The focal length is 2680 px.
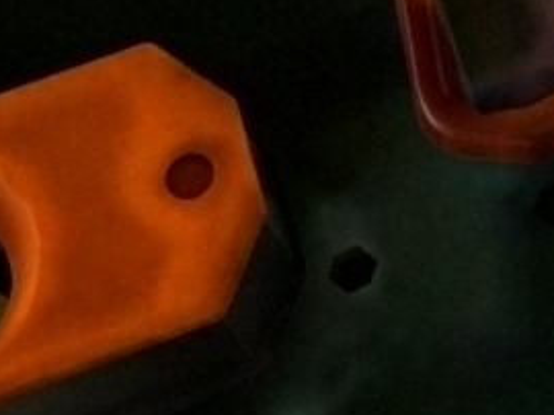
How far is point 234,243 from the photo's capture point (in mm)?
301

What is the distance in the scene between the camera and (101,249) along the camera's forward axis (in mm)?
305

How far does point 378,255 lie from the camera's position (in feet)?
1.025

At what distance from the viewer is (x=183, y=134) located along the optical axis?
309 mm

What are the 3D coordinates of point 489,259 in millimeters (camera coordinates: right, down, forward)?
(24, 6, 307)

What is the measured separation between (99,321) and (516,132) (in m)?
0.051

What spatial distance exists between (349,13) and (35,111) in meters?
0.051

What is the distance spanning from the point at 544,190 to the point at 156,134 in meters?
0.045

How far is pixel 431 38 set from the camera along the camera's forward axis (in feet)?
1.026

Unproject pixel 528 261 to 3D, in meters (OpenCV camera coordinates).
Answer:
(0.028, 0.006, 0.305)

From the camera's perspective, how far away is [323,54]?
33.0cm

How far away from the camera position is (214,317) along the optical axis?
298mm

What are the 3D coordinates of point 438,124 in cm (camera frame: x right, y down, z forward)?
(1.8, -0.9, 30.7)

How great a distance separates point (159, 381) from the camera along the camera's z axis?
30.9 cm

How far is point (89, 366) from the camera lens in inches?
11.82

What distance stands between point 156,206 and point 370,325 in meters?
0.028
